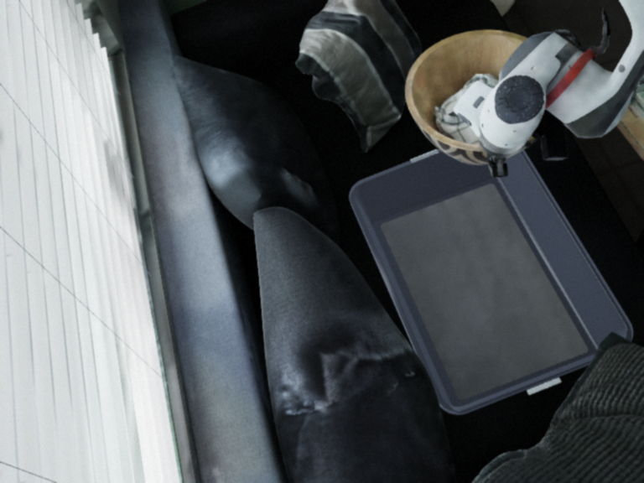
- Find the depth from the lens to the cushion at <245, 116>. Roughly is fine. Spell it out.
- one hundred fifty-two centimetres
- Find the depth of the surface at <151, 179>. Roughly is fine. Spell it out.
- one hundred forty-four centimetres
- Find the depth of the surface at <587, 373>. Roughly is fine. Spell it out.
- one hundred twenty-six centimetres
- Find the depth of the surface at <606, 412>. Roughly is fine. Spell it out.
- one hundred seventeen centimetres
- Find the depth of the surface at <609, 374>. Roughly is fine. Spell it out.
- one hundred twenty-two centimetres
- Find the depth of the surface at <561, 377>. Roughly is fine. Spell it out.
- one hundred forty-six centimetres
